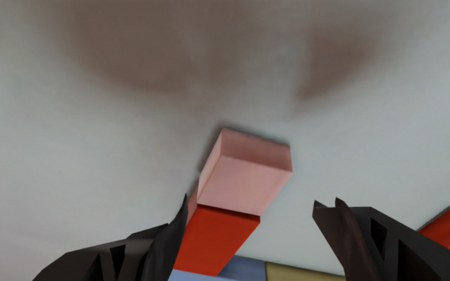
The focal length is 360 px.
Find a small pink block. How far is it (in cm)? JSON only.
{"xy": [261, 162], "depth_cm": 12.8}
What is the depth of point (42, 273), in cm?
7.3
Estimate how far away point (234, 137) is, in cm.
13.1
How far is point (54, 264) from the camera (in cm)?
7.5
